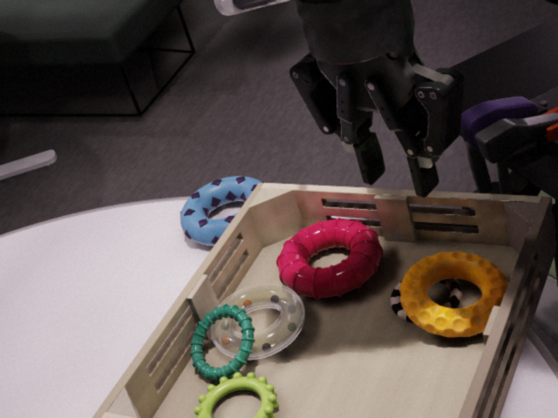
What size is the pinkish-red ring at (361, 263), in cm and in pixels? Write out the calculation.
Physical size ≈ 9.5 cm
Edges: (280, 280), (378, 236)
Size in pixels = sqrt((378 - 280)^2 + (280 - 236)^2) = 107 px
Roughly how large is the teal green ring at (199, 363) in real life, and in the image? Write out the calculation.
Physical size ≈ 6.3 cm
Edges: (204, 376), (240, 309)
Size in pixels = sqrt((240 - 204)^2 + (376 - 309)^2) = 76 px
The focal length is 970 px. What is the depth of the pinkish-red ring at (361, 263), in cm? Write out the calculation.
Depth = focal length * physical size / size in pixels = 970 * 9.5 / 107 = 86.1 cm
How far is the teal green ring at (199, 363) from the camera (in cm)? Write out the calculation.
Depth = focal length * physical size / size in pixels = 970 * 6.3 / 76 = 80.4 cm
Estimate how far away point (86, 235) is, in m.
1.04
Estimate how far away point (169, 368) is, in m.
0.82
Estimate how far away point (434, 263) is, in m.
0.80
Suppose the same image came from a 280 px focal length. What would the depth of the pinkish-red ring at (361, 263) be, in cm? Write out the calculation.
Depth = focal length * physical size / size in pixels = 280 * 9.5 / 107 = 24.9 cm
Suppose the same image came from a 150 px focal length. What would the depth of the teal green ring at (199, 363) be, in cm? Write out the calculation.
Depth = focal length * physical size / size in pixels = 150 * 6.3 / 76 = 12.4 cm
